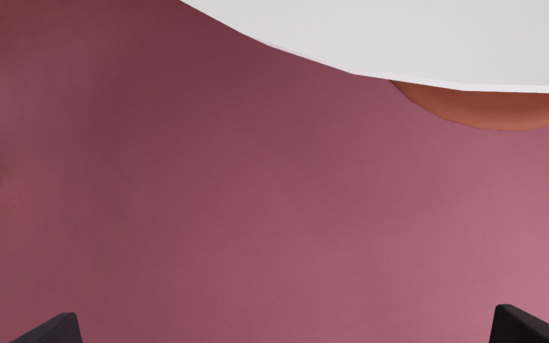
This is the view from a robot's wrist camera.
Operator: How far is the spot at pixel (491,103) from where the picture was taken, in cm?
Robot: ~107.6 cm.
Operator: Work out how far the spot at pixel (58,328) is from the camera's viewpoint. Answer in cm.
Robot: ~10.1 cm.
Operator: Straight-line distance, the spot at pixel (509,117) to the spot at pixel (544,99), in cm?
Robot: ~7.7 cm.
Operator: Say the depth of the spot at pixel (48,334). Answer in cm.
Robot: ~9.7 cm.
